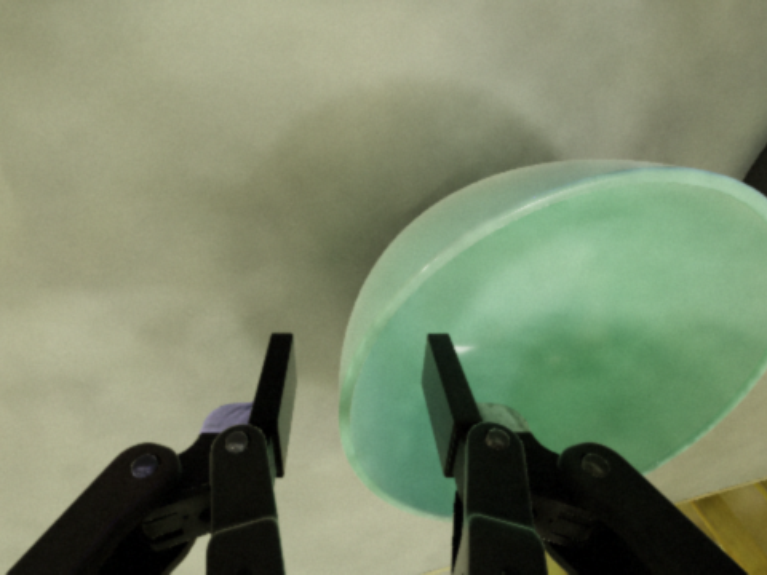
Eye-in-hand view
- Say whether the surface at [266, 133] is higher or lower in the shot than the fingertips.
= higher
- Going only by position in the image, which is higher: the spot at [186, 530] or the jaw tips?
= the jaw tips
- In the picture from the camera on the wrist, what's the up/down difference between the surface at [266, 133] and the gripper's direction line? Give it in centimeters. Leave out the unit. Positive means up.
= +6
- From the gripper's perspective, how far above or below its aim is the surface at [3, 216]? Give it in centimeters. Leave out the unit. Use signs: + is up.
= +4
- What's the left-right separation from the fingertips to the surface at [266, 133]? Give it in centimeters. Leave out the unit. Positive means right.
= -3
